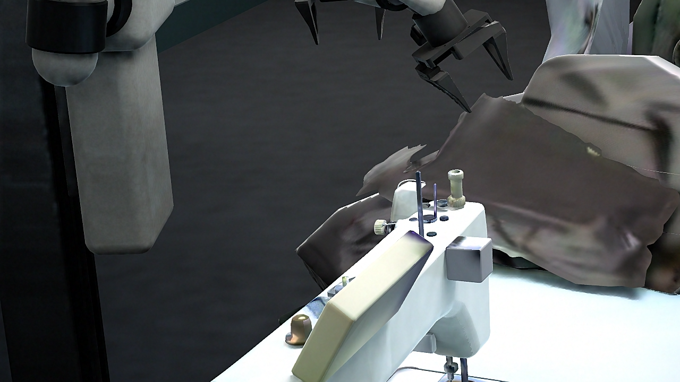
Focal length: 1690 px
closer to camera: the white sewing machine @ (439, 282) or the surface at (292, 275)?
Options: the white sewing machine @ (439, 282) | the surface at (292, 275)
the white sewing machine @ (439, 282)
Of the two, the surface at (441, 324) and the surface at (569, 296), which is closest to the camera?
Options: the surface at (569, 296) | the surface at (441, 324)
the surface at (441, 324)
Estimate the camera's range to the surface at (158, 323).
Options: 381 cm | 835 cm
381 cm
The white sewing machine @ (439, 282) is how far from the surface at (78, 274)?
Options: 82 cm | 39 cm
82 cm
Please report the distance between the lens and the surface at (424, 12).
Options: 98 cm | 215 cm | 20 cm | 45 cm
215 cm
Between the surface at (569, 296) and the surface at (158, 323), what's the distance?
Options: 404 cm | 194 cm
194 cm
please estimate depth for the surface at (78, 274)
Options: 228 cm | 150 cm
228 cm
